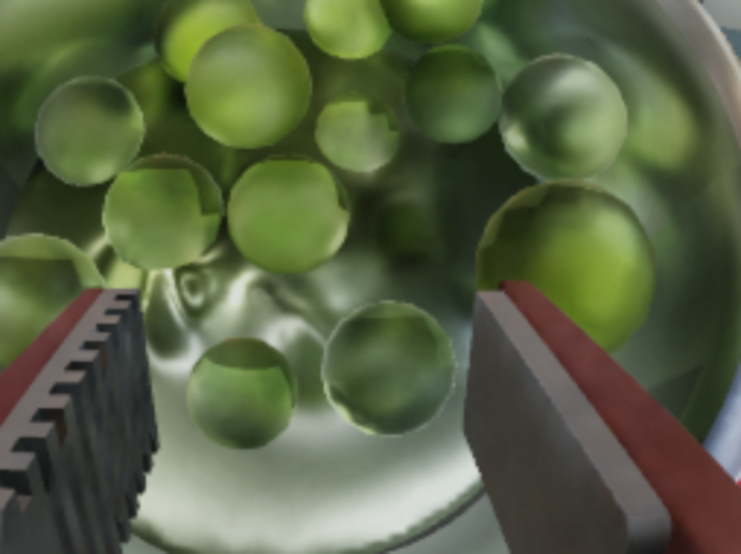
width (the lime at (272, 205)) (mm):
23
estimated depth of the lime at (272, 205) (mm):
120
